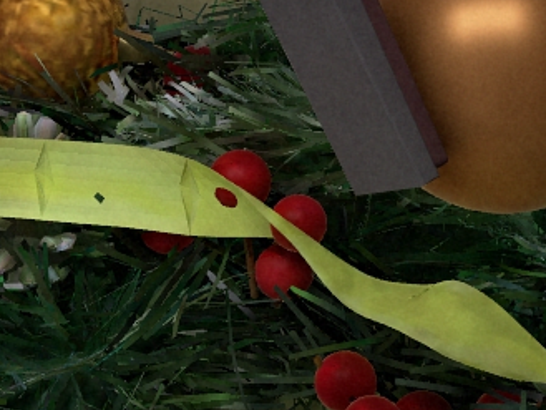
Tell me how far into the scene the yellow ribbon at column 155, row 203 sits, measured from the camera. Reply in plain English. Answer: It's roughly 71.2 cm from the lens.
Estimate how far from the lens point column 284, row 131 is. Reply in plain English. Answer: 70.2 cm from the camera.
Estimate how far from the lens point column 63, row 336 is. Reply in plain English. Answer: I'd say 72.3 cm.
Taking 40 cm as the threshold, is point column 195, row 73 beyond it from the camera? True or false? Answer: True
Not the pixel distance, the real one: how far is the yellow ribbon at column 155, row 203 from point column 67, row 304? Reply in plain English. Answer: That's roughly 4.2 cm.
From the camera, how far is point column 55, row 75? Reply in plain English. Answer: Close to 73.4 cm.
